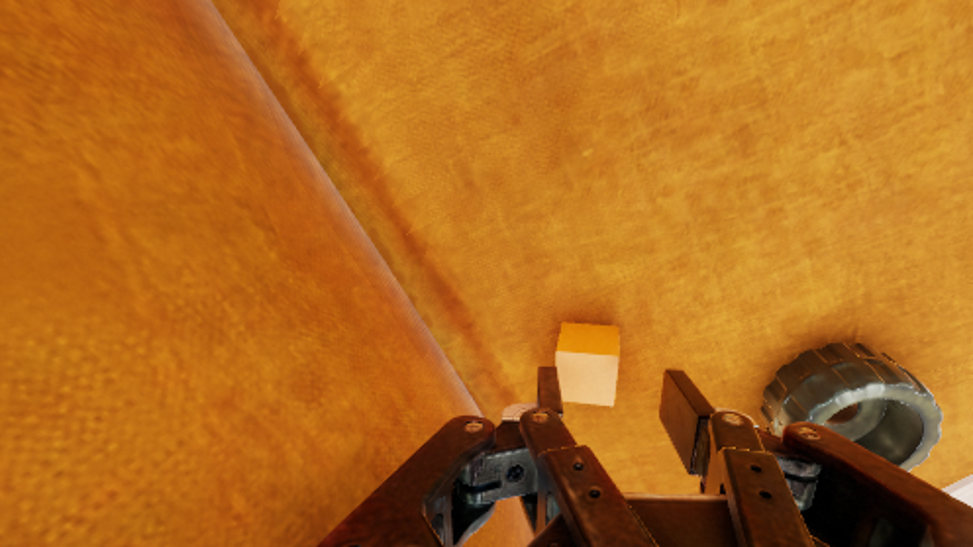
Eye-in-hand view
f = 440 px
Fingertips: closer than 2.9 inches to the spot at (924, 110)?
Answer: no
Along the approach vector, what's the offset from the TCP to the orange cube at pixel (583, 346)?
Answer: about 1.4 centimeters
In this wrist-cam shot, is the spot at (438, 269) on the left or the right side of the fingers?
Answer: left
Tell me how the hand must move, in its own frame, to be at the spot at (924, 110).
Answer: 10.9 centimeters right, 10.2 centimeters up and 1.2 centimeters forward
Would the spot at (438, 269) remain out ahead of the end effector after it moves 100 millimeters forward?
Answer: no
